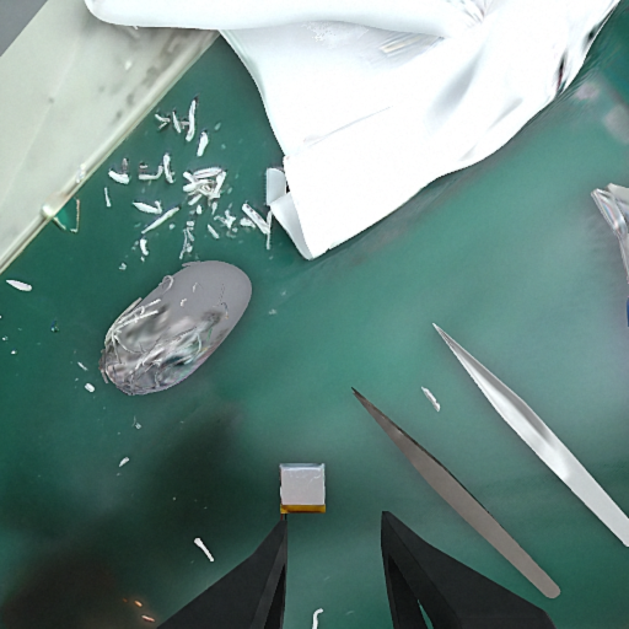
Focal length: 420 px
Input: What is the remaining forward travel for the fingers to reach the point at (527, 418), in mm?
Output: 18 millimeters.
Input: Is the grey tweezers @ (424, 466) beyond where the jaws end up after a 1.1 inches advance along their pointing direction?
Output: No.
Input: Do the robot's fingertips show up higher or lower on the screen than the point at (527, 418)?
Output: Lower.
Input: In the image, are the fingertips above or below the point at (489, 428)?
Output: Below.
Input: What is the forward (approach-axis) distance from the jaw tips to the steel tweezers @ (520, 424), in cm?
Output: 1.8 centimeters.
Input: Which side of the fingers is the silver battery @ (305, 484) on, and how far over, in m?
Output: Left by 0.011 meters.
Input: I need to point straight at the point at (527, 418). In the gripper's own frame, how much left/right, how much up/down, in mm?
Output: Right by 77 millimeters; up by 36 millimeters.
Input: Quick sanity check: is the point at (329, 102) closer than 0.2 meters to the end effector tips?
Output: Yes.
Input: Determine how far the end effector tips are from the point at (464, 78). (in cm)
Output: 16.4 centimeters.
